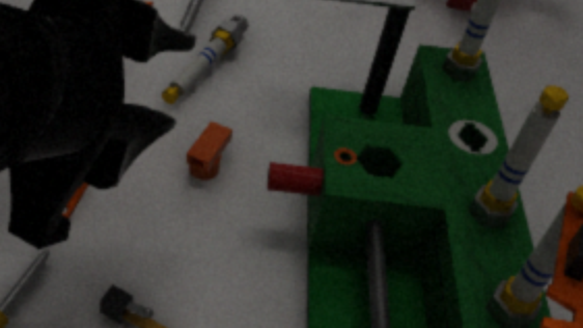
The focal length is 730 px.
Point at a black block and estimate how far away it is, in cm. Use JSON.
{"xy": [137, 314], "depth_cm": 41.6}
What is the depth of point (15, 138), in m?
0.257
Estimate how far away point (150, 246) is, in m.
0.468
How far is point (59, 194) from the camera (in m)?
0.315
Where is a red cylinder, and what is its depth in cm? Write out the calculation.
Position in the image: (299, 179)
Opposite edges: (267, 175), (321, 182)
Size in pixels = sqrt((321 - 267)**2 + (182 - 175)**2) = 54 px
Physical size ~ 3.3 cm
Depth = focal length * physical size / size in pixels = 730 * 3.3 / 54 = 44.6 cm
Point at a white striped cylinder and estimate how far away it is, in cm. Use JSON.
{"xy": [225, 44], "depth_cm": 59.3}
